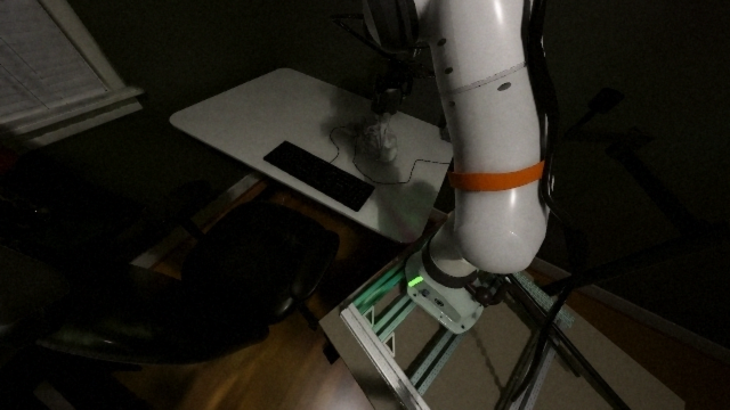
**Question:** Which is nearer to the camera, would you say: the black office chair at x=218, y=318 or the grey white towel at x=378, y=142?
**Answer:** the black office chair

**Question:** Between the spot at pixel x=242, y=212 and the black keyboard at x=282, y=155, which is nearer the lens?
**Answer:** the black keyboard at x=282, y=155

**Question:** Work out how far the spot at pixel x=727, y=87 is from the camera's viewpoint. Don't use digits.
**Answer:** sixty-nine centimetres

